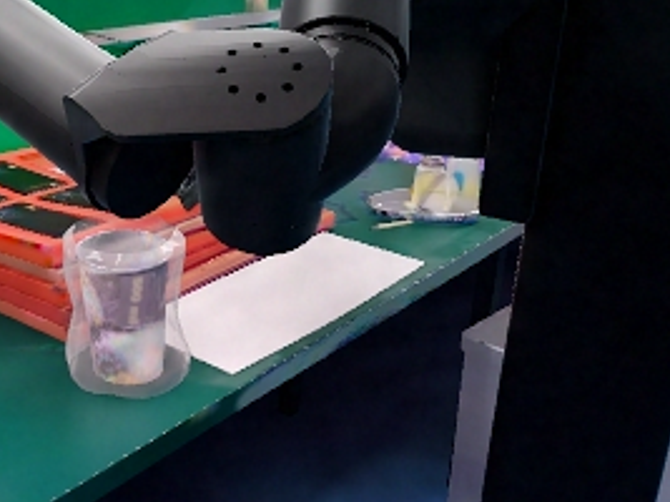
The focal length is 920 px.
### between the point at (x=473, y=407) and the point at (x=13, y=199) which is further from camera
the point at (x=473, y=407)

### between the white mat at (x=282, y=309) and the point at (x=355, y=8) which is further from camera
the white mat at (x=282, y=309)

### between the point at (x=515, y=114) and the point at (x=410, y=259) which is further from camera
the point at (x=410, y=259)

### between the point at (x=510, y=330) and the point at (x=114, y=99) which is further from camera
the point at (x=510, y=330)

### Estimate how far the point at (x=355, y=8) lies from the white mat at (x=282, y=309) in the physical scene. Give it in centimetres.
~66.8 centimetres

